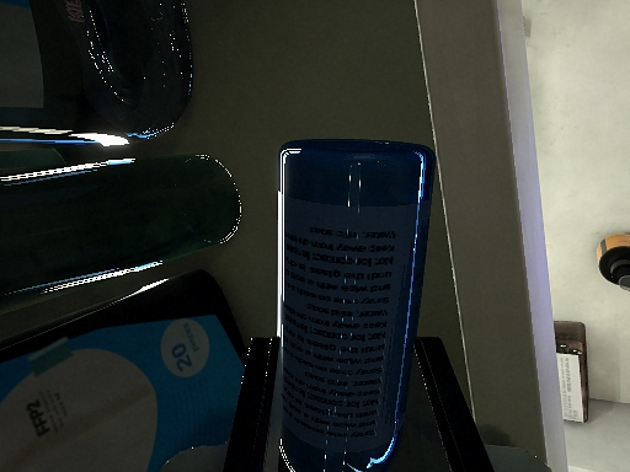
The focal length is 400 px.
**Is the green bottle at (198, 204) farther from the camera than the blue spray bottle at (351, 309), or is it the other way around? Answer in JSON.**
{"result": "green bottle"}

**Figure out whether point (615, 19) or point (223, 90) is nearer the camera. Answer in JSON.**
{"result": "point (223, 90)"}

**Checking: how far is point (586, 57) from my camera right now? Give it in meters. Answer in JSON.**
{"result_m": 0.505}

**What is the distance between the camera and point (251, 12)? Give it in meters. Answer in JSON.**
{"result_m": 0.130}

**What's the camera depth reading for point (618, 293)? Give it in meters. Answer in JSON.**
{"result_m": 0.549}

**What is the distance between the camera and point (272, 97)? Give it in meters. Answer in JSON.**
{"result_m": 0.134}

